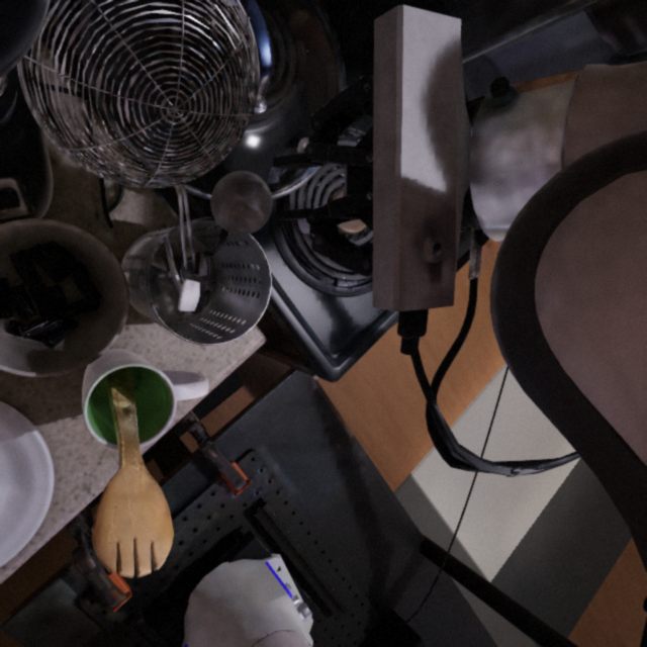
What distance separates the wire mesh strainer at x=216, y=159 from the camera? 368 mm
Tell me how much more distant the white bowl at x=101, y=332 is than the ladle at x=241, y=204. 113 mm
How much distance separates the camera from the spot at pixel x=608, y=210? 134 mm
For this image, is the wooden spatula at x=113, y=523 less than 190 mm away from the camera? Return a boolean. False
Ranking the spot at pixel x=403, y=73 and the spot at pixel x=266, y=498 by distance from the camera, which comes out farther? The spot at pixel x=266, y=498
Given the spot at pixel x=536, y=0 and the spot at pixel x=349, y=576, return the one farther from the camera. The spot at pixel x=349, y=576
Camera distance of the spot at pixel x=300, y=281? 658 mm
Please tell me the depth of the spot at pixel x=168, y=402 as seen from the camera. 506 mm
